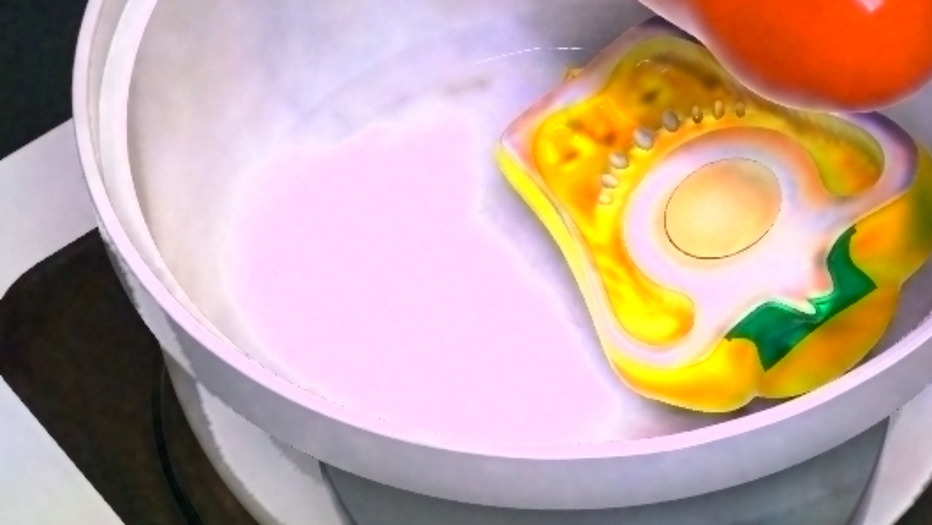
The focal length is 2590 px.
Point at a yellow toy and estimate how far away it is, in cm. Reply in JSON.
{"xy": [728, 196], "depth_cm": 33.5}
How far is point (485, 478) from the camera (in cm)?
27.3
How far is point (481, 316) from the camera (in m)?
0.350
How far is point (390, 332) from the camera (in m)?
0.349
